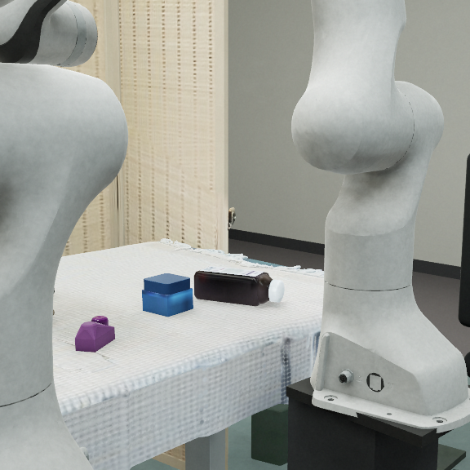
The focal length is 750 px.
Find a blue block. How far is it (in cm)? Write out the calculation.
Position in the image: (156, 294)
Edge pixels: (142, 294), (192, 294)
Size in pixels = 192 - 142 = 50 px
Real size ≈ 8.7 cm
Depth = focal length × real size / size in pixels = 750 × 8.7 / 50 = 130.5 cm
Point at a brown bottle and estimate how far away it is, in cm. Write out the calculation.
Position in the image: (206, 282)
Edge pixels: (194, 282), (268, 289)
Size in pixels = √((268 - 194)² + (289 - 282)²) = 74 px
Real size ≈ 14.3 cm
Depth = focal length × real size / size in pixels = 750 × 14.3 / 74 = 144.9 cm
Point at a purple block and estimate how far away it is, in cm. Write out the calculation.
Position in the image: (97, 335)
Edge pixels: (75, 347), (108, 324)
Size in pixels = √((108 - 75)² + (347 - 324)²) = 40 px
Real size ≈ 6.1 cm
Depth = focal length × real size / size in pixels = 750 × 6.1 / 40 = 114.4 cm
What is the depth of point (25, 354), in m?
0.55
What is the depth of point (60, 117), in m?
0.55
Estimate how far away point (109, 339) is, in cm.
114.0
